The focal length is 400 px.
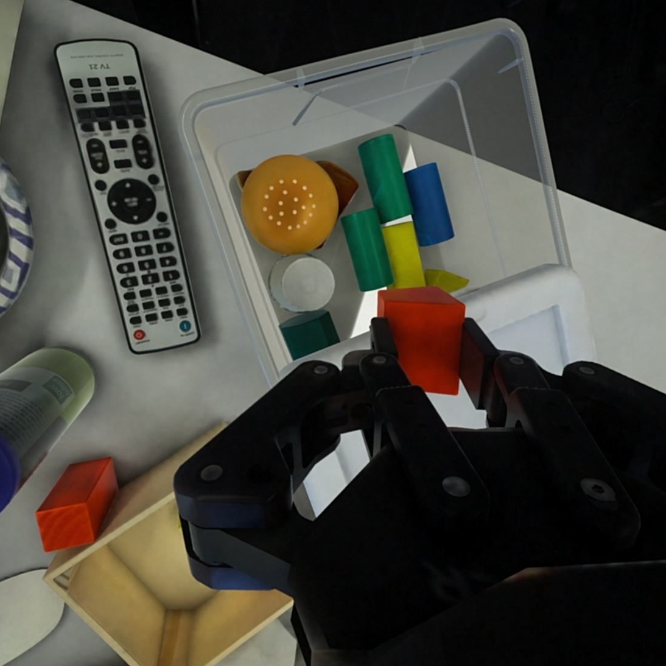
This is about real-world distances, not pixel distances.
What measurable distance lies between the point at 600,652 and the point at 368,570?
38 mm

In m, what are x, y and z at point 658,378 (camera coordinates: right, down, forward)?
(0.364, 0.050, 0.451)

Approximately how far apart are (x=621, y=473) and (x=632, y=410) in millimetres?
29

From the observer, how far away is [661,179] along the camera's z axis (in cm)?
132.1

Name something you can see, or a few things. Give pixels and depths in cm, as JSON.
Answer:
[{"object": "remote control", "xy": [150, 322], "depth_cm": 28.6}, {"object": "green toy cylinder", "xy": [388, 204], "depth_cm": 30.3}, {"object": "toy burger bun", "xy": [299, 187], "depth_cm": 28.0}]

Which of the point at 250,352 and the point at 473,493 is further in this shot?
the point at 250,352

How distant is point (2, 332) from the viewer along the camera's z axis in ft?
0.925

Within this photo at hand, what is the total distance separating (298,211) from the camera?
282 millimetres

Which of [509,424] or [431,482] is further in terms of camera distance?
[509,424]

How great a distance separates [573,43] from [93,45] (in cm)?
142.5

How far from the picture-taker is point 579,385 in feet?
0.381

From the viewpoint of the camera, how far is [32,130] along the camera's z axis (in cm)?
26.2

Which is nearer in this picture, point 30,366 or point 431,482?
point 431,482

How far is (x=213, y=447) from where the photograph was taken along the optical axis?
9.0 centimetres

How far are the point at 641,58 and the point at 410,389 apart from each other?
1.707 m

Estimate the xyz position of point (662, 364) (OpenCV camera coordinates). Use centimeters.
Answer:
(36.7, 3.5, 44.8)

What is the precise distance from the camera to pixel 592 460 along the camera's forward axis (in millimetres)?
80

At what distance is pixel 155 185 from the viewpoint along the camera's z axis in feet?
0.882
